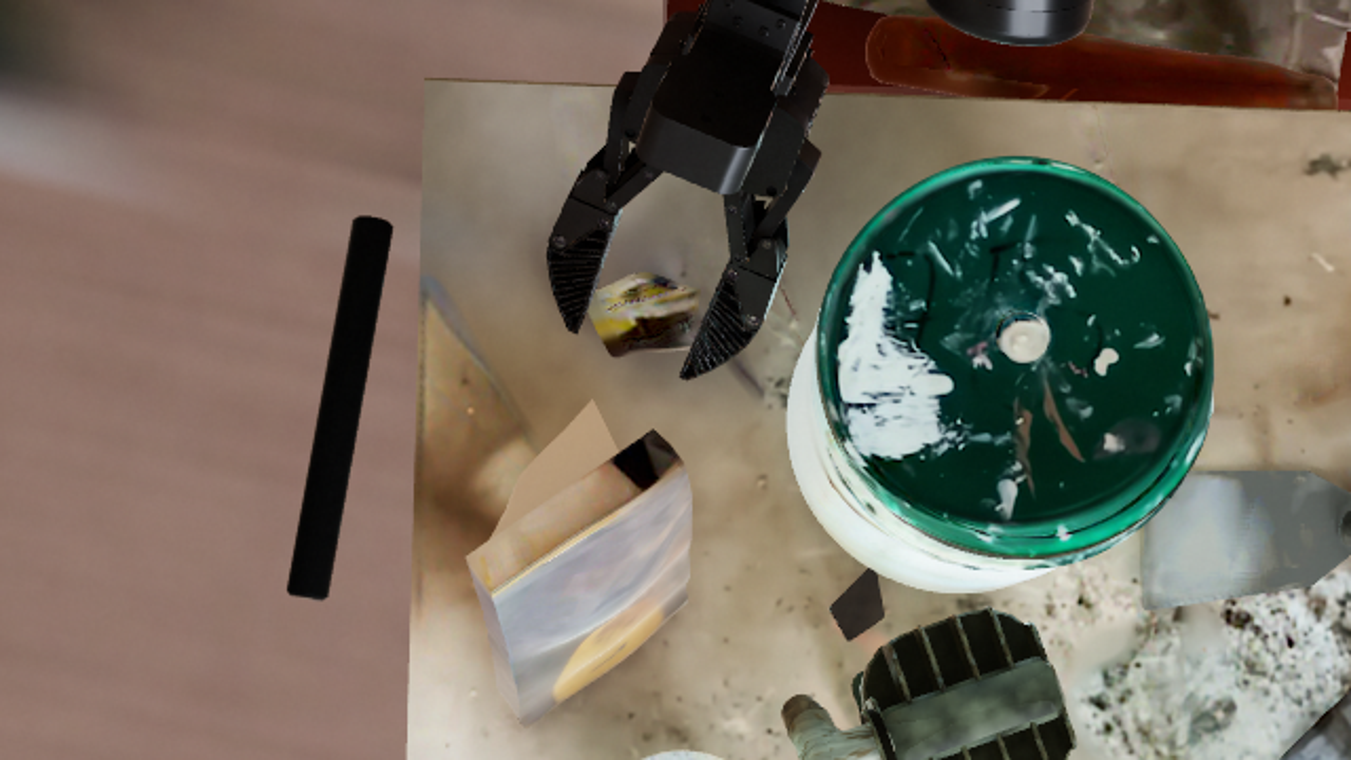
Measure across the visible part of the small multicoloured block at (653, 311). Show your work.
Actual size ≈ 5.1 cm
Edges: (591, 318), (698, 307)
Apparent size = √((698 - 591)² + (318 - 307)²) = 108 px
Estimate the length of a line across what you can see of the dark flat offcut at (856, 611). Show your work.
Actual size ≈ 2.9 cm
Edges: (840, 628), (880, 589)
Apparent size = √((880 - 840)² + (628 - 589)²) = 56 px
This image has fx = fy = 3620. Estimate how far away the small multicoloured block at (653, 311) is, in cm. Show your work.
Distance from the camera = focal length × actual size / apparent size = 3620 × 5.1 / 108 = 170.9 cm
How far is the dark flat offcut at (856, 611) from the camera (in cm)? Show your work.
Distance from the camera = focal length × actual size / apparent size = 3620 × 2.9 / 56 = 187.5 cm
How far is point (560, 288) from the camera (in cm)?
169.5
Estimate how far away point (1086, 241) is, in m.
1.656
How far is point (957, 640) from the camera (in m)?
1.744
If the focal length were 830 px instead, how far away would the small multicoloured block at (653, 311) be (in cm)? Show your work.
Distance from the camera = focal length × actual size / apparent size = 830 × 5.1 / 108 = 39.2 cm
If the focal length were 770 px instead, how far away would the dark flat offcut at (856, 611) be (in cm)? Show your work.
Distance from the camera = focal length × actual size / apparent size = 770 × 2.9 / 56 = 39.9 cm
